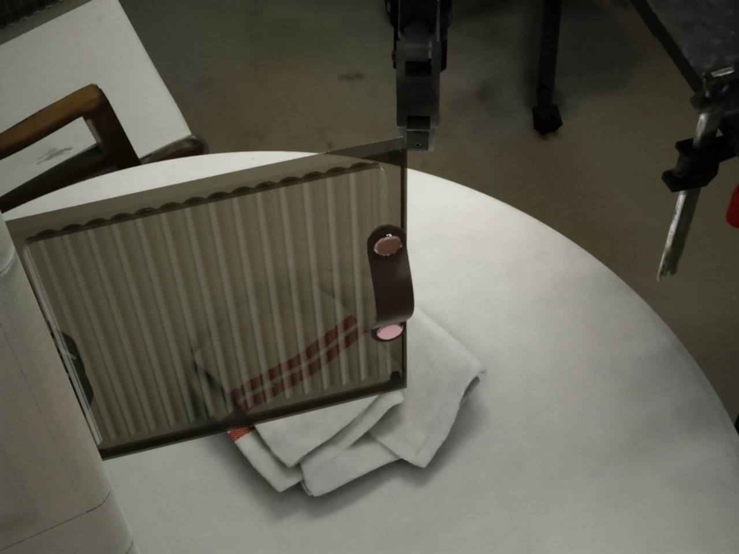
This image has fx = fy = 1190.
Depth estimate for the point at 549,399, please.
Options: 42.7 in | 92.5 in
42.7 in
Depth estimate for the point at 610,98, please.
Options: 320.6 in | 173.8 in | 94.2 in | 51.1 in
94.2 in
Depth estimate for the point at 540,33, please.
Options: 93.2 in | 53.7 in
93.2 in
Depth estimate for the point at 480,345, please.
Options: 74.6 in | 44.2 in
44.2 in
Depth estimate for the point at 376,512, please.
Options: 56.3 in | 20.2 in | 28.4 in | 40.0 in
40.0 in
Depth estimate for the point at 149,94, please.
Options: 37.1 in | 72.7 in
72.7 in
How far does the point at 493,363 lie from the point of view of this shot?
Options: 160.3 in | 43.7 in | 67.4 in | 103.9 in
43.7 in
